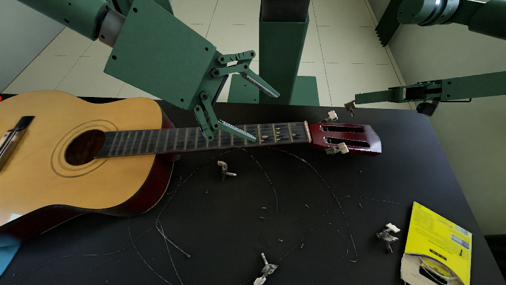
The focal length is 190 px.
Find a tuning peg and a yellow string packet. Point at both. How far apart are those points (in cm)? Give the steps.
Tuning peg: at (384, 233), depth ≈ 36.0 cm
Yellow string packet: at (443, 239), depth ≈ 36.0 cm
Difference in the image plane ≈ 11.4 cm
Depth difference = 36.0 - 36.0 = 0.0 cm
Straight-line distance = √(difference in the image plane² + depth difference²) = √(11.4² + 0.0²) = 11.4 cm
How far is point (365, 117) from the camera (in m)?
0.521
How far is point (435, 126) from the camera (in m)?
1.273
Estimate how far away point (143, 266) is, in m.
0.362
